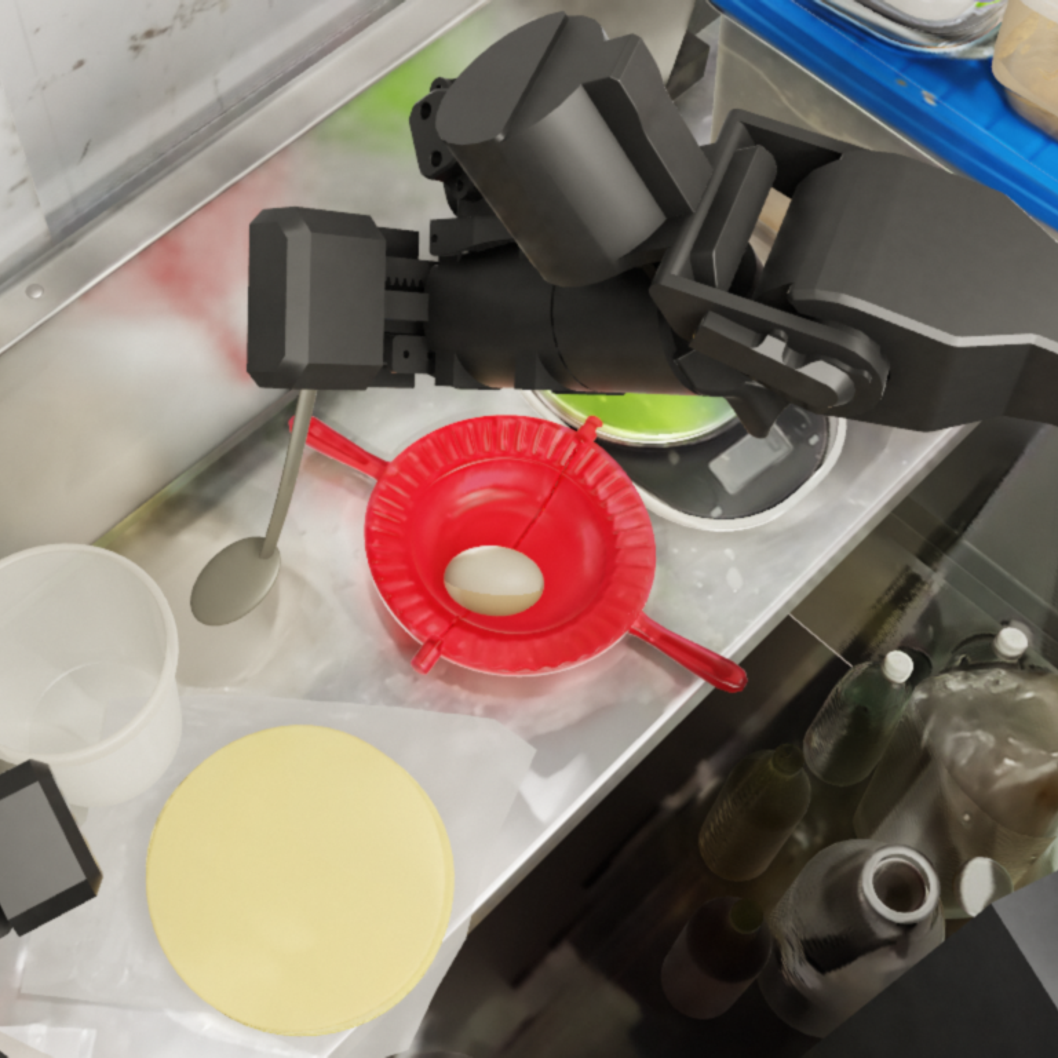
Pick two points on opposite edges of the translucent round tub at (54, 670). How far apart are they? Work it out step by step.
Actual size ≈ 11.5 cm
Edges: (11, 762), (134, 563)
Apparent size = √((134 - 11)² + (762 - 563)²) = 234 px
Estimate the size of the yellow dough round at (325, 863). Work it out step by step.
Actual size ≈ 15.3 cm
Edges: (161, 946), (431, 811)
Apparent size = √((431 - 161)² + (946 - 811)²) = 302 px
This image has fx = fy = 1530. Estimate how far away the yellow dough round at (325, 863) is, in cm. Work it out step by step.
Depth = focal length × actual size / apparent size = 1530 × 15.3 / 302 = 77.5 cm
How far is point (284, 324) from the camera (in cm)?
51.5
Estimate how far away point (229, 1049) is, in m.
0.76
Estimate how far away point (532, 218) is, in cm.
45.9
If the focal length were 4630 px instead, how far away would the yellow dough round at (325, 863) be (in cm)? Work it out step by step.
Depth = focal length × actual size / apparent size = 4630 × 15.3 / 302 = 234.6 cm
